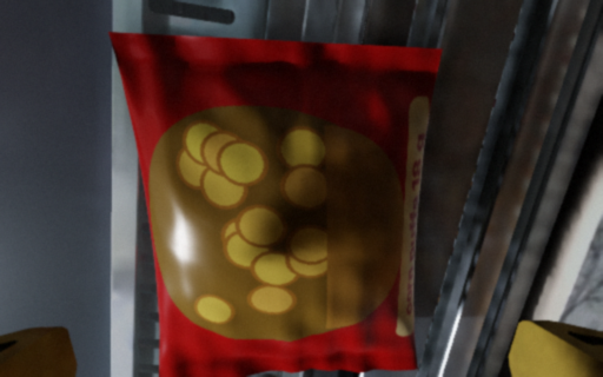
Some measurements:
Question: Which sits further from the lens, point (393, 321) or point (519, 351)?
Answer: point (393, 321)

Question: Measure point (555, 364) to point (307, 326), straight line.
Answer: 59 mm

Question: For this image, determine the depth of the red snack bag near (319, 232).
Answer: 100 mm

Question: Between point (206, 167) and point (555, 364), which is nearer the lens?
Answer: point (555, 364)

